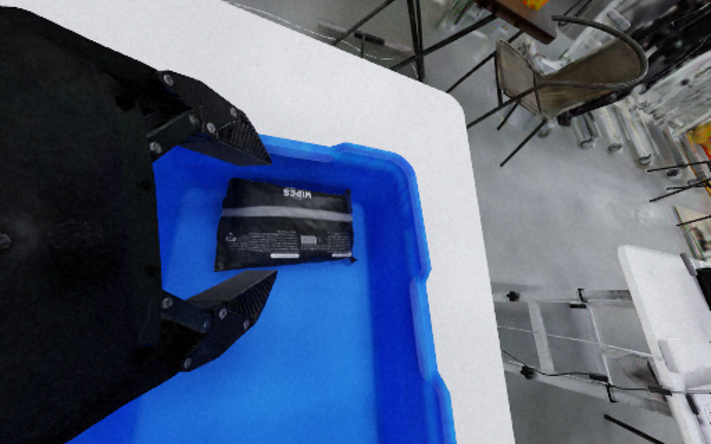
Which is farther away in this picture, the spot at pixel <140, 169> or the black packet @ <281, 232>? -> The black packet @ <281, 232>
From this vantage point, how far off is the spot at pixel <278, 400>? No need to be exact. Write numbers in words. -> Nineteen centimetres
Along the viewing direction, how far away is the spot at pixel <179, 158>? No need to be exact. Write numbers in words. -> Eighteen centimetres
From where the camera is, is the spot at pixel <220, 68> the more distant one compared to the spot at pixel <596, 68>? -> No
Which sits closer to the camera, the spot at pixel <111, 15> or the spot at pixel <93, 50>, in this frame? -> The spot at pixel <93, 50>
